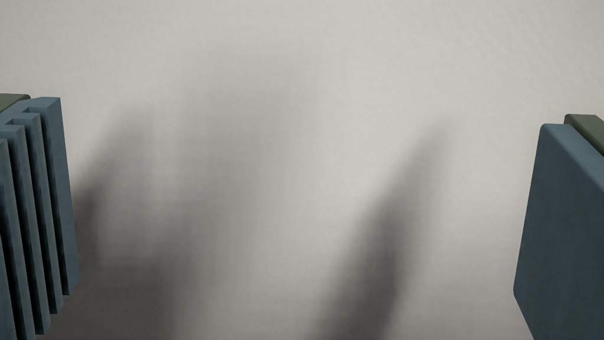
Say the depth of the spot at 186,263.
The spot at 186,263 sits about 14.7 centimetres away.
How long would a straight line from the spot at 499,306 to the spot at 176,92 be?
roughly 8.3 centimetres
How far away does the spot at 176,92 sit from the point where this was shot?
Roughly 14.5 centimetres.
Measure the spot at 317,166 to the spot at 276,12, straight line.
roughly 3.4 centimetres
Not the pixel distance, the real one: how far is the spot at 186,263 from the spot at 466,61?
About 7.3 centimetres.
